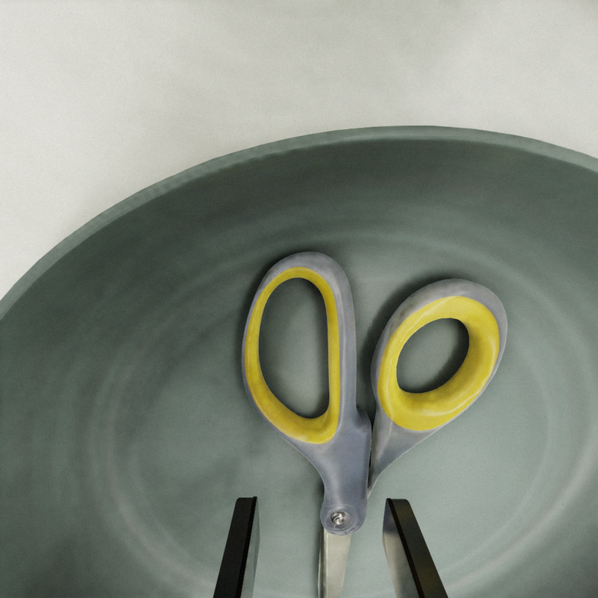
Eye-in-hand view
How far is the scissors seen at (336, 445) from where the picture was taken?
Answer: Estimated at 90 mm.
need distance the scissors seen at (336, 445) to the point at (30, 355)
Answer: About 97 mm, straight-line.
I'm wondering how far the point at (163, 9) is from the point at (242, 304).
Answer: Approximately 84 mm.
